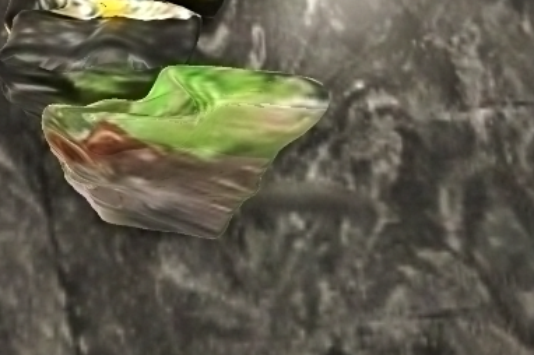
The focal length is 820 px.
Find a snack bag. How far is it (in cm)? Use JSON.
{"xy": [196, 118], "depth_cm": 43.4}
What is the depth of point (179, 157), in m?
0.460
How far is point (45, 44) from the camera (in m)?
0.440
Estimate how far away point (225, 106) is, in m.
0.425
